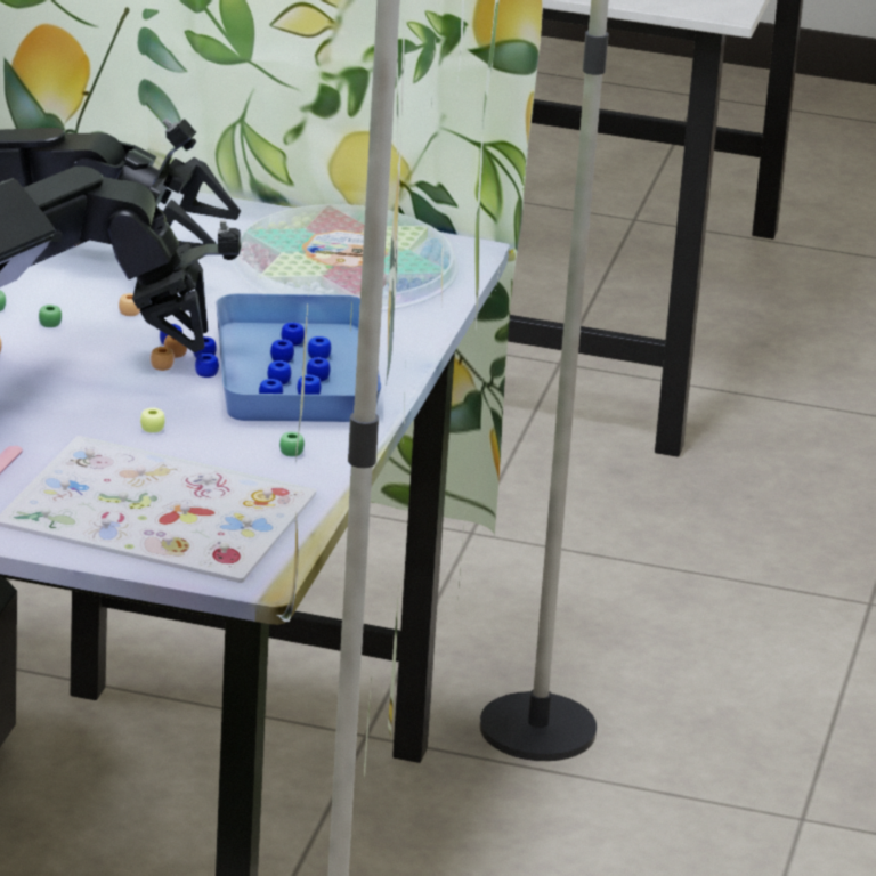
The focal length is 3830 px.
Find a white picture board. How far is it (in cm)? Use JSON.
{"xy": [145, 525], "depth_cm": 414.4}
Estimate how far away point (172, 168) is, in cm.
469.2
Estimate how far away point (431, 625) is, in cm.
506.3
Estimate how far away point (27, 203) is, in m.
4.275
